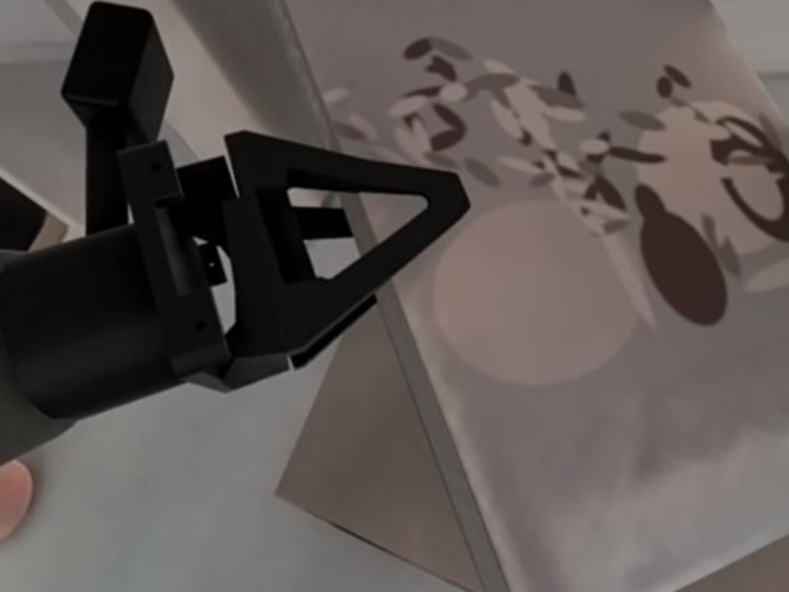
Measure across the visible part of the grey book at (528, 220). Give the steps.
Actual span ≈ 17.0 cm
Edges: (375, 297), (771, 98)
Apparent span = √((771 − 375)² + (297 − 98)²) = 443 px
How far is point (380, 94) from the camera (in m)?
0.195
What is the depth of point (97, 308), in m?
0.156
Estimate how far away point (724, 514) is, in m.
0.161
